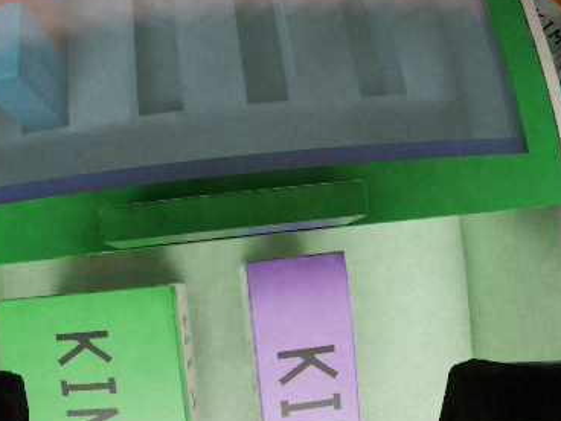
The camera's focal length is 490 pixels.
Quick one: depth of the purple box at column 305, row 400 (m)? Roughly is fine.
0.14
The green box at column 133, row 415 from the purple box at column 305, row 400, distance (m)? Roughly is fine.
0.05
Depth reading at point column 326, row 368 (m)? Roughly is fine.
0.14
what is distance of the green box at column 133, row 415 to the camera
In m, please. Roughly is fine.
0.14
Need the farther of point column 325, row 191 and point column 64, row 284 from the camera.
point column 64, row 284
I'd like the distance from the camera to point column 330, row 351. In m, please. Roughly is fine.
0.14
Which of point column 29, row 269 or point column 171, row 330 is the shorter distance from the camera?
point column 171, row 330
